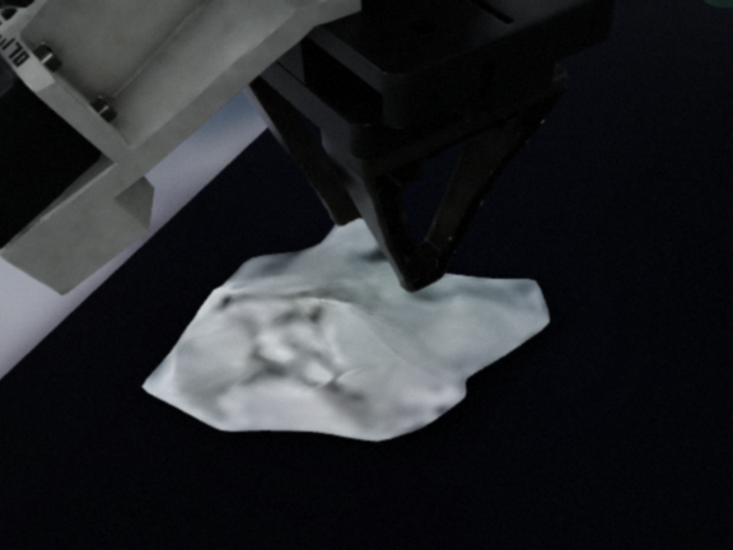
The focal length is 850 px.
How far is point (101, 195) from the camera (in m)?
0.172
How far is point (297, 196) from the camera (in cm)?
42.3
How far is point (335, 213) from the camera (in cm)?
27.1
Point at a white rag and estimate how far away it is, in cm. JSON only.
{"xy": [276, 371], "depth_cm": 33.6}
